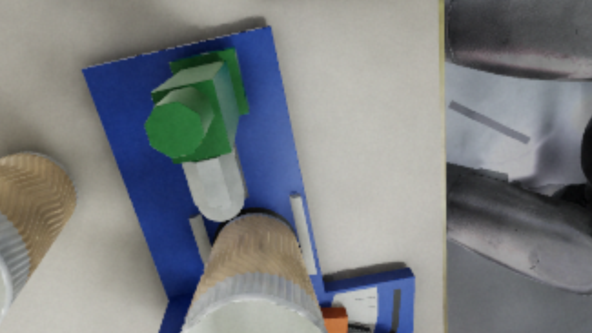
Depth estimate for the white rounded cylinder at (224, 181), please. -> 0.151m
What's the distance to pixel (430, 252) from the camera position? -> 0.273m
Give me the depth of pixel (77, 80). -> 0.203m
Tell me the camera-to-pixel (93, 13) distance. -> 0.189m
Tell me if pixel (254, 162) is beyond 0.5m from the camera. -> no
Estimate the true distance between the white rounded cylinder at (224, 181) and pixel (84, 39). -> 0.127m
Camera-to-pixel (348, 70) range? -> 0.216m
